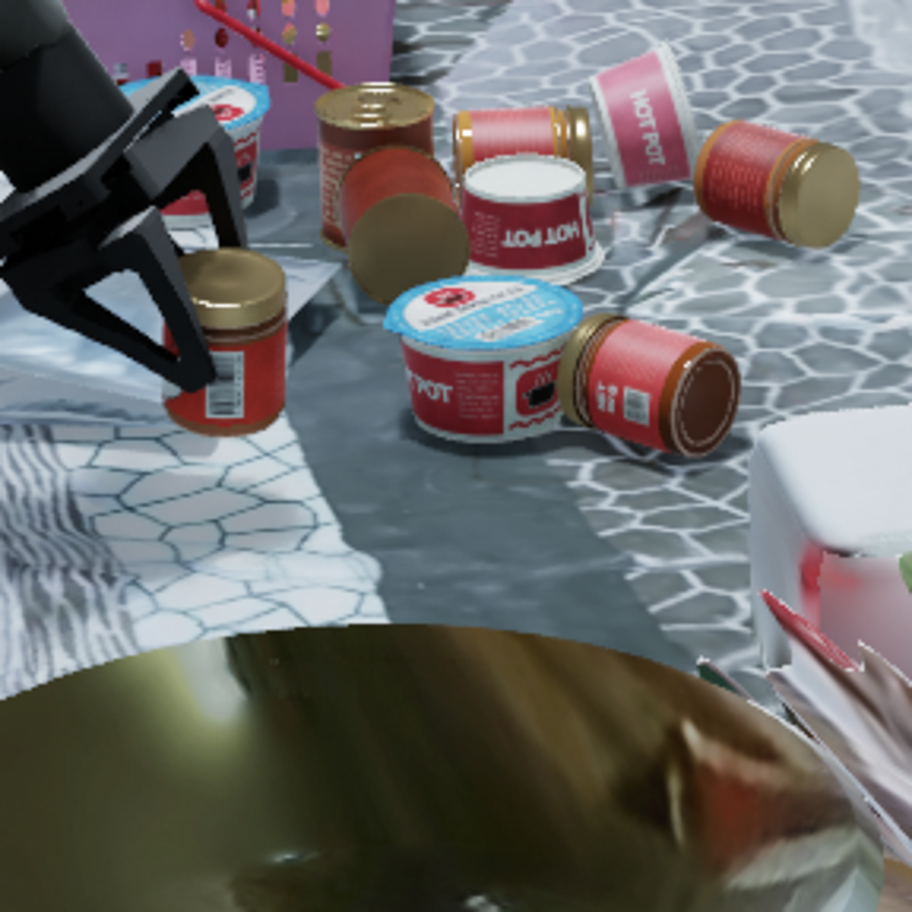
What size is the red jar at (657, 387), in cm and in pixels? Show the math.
Actual span ≈ 6.8 cm
Opposite edges: (579, 363), (737, 412)
Apparent span = √((737 - 579)² + (412 - 363)²) = 165 px
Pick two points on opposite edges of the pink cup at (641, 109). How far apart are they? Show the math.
Actual span ≈ 5.9 cm
Opposite edges: (627, 60), (663, 183)
Apparent span = √((663 - 627)² + (183 - 60)²) = 128 px
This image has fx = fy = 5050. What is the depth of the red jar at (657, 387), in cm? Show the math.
Distance from the camera = focal length × actual span / apparent span = 5050 × 6.8 / 165 = 208.1 cm
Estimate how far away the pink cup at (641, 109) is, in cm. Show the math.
Distance from the camera = focal length × actual span / apparent span = 5050 × 5.9 / 128 = 232.8 cm
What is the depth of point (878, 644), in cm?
179.0
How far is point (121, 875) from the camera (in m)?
1.73
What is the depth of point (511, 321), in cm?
209.2
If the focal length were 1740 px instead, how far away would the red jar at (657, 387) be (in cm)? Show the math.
Distance from the camera = focal length × actual span / apparent span = 1740 × 6.8 / 165 = 71.7 cm
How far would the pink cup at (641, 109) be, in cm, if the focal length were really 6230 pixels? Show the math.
Distance from the camera = focal length × actual span / apparent span = 6230 × 5.9 / 128 = 287.2 cm
